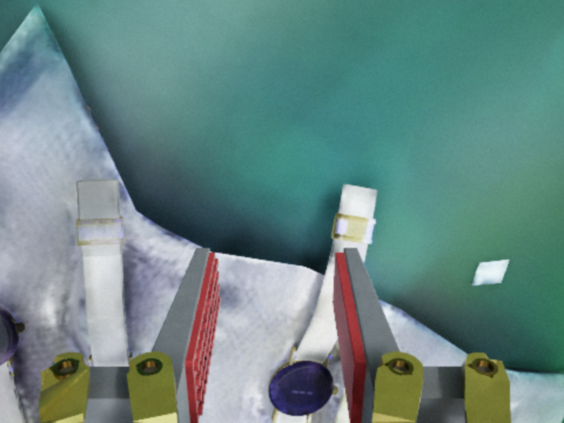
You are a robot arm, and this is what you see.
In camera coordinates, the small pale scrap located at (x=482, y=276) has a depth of 31.6cm.
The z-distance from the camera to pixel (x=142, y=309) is 27.7cm.
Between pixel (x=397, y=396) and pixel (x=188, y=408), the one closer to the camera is pixel (x=397, y=396).
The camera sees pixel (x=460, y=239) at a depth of 30.7cm.
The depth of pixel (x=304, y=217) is 28.8cm.
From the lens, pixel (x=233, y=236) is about 28.6cm away.
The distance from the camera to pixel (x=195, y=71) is 25.1cm.
